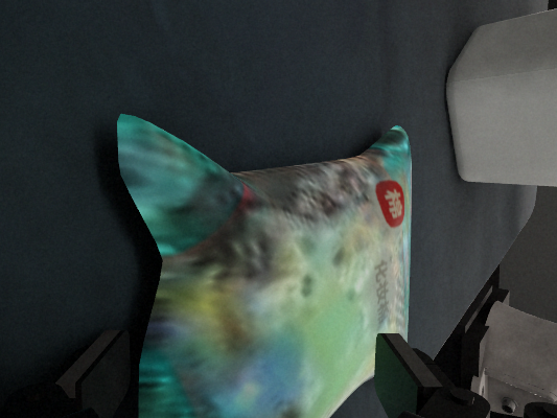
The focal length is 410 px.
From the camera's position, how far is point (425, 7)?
33.8 cm

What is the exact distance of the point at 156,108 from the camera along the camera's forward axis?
0.149m

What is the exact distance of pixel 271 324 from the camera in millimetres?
159

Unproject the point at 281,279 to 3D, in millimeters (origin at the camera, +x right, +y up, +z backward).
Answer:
(1, -27, -161)

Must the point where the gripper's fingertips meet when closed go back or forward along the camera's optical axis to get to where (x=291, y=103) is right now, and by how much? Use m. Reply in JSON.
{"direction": "forward", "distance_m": 0.062}

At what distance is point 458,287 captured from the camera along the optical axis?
0.482 metres

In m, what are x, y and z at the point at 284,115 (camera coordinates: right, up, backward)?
(0.003, 0.047, -0.207)

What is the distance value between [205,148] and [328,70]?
0.340ft

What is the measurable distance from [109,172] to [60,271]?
1.38 inches

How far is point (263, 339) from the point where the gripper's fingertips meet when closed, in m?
0.009

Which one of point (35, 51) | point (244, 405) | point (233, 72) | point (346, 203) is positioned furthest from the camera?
point (346, 203)

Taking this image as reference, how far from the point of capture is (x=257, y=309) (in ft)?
0.506

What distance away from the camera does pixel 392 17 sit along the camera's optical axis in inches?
11.52

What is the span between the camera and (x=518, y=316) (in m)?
0.556

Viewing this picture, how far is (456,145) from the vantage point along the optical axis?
1.364 ft

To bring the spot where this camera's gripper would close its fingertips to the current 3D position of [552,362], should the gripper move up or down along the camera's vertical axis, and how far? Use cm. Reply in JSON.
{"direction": "down", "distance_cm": 13.0}

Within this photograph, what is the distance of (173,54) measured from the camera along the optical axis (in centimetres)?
15.3

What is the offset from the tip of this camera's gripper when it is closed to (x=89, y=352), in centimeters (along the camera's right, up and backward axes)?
(-4.6, 0.9, 3.0)

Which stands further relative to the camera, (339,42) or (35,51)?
(339,42)

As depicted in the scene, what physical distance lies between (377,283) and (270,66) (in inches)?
4.87

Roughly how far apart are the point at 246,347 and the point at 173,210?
0.192ft

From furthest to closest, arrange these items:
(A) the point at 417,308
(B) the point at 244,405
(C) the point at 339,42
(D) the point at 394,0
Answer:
(A) the point at 417,308, (D) the point at 394,0, (C) the point at 339,42, (B) the point at 244,405

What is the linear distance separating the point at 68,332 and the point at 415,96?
11.88 inches

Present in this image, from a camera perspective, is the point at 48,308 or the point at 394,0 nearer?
the point at 48,308

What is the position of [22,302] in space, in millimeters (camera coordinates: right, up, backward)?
(-75, -27, -118)

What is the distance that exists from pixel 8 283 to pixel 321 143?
168 millimetres

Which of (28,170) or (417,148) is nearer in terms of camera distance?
(28,170)
